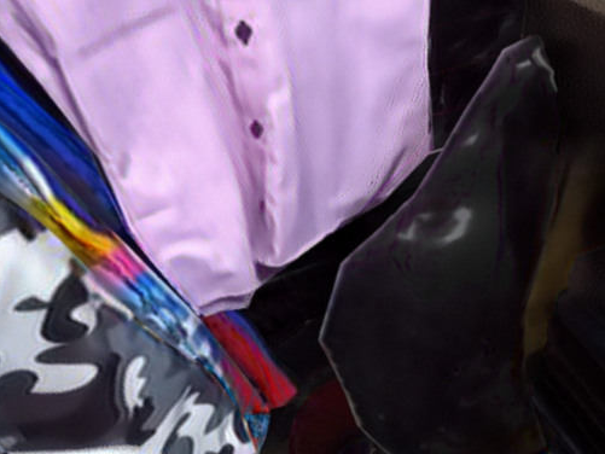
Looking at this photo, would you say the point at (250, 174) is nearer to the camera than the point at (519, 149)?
No.
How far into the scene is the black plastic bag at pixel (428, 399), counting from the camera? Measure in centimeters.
49.6 centimetres.
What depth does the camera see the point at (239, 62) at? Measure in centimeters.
45.1 centimetres.
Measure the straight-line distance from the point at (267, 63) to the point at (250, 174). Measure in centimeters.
10.1 centimetres.
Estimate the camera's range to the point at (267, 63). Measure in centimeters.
46.1 centimetres.
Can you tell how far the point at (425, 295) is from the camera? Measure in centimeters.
43.7 centimetres.
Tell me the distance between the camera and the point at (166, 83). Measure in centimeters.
42.2 centimetres.
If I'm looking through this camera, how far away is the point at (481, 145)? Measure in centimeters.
38.1 centimetres.
